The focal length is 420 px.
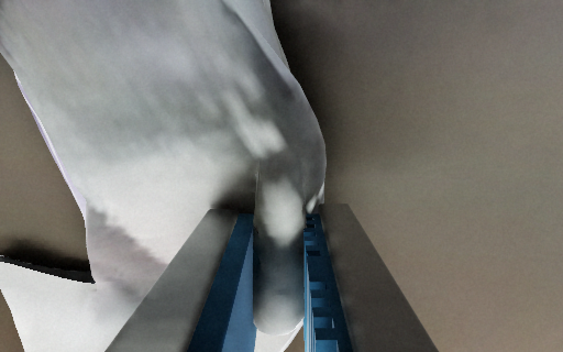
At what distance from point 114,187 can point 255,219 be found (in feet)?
0.091

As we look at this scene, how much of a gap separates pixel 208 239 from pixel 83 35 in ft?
0.143

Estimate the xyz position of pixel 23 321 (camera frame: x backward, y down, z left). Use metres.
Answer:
(-0.097, 0.034, 0.060)

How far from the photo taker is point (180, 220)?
0.260 ft

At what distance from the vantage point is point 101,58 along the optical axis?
76 mm

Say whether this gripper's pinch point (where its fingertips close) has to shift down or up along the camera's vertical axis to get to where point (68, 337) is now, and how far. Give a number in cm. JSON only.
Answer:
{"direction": "down", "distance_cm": 2.1}

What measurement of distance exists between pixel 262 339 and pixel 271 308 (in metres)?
0.049

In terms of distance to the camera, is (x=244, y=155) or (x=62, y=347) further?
(x=62, y=347)

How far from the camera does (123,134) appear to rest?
3.02 inches

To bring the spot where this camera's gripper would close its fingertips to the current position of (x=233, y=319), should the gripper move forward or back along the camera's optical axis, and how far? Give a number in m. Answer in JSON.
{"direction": "back", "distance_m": 0.037}

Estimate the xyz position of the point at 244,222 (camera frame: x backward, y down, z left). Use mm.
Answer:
(-72, 8, 6)

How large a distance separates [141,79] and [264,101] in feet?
0.075

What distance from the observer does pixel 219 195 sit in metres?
0.077

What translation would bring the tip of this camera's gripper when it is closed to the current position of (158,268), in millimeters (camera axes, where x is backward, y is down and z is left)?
(-7, 3, 26)

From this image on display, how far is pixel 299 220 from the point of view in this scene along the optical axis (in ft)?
0.230

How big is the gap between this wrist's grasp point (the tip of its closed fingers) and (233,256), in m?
0.026

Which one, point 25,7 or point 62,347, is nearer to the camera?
point 25,7

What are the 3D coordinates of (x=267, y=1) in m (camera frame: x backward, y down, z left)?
(-0.074, -0.031, 0.002)

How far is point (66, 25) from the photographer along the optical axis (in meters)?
0.073

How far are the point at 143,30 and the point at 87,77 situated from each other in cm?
1.4

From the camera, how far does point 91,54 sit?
7.5 centimetres

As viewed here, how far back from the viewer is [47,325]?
0.097 metres

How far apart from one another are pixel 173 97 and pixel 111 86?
12mm

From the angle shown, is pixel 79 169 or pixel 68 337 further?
pixel 68 337

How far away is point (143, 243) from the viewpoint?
0.274 ft
